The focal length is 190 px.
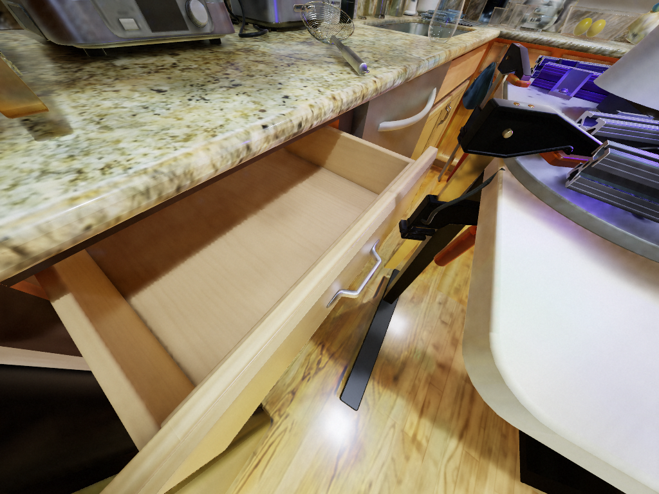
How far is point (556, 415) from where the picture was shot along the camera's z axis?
0.212ft

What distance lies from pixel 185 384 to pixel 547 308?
28.6cm

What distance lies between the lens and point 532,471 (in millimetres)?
353

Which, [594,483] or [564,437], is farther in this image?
[594,483]

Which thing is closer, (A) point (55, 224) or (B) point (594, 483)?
(A) point (55, 224)

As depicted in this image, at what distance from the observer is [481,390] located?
0.082 m

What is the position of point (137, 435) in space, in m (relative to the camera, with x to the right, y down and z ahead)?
(-0.120, 0.118, 0.120)

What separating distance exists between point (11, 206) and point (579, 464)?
31.5 centimetres

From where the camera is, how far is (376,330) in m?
0.875

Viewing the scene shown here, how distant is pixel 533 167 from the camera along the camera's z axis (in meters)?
0.145

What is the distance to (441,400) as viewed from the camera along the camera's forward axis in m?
0.801

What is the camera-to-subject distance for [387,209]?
228 mm

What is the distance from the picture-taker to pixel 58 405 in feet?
0.609

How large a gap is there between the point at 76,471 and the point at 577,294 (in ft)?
1.235

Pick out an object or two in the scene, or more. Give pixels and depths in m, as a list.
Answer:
- drinking glass [448,17]: 0.584 m
- silver handled utensil [349,54]: 0.377 m

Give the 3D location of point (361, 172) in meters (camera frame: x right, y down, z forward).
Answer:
(0.069, -0.157, 0.409)

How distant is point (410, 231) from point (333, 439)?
0.871 meters

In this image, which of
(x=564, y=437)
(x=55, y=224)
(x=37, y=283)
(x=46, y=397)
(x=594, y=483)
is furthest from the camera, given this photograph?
(x=594, y=483)
